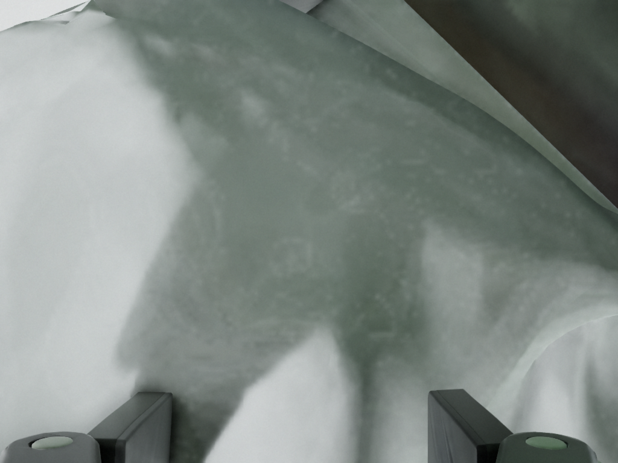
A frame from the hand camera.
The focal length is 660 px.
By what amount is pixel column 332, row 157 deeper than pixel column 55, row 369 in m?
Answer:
0.053 m.
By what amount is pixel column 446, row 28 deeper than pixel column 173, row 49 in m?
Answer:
0.205 m.
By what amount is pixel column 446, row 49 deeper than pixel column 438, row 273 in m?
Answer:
0.198 m.
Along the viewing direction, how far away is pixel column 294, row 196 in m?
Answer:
0.164 m.
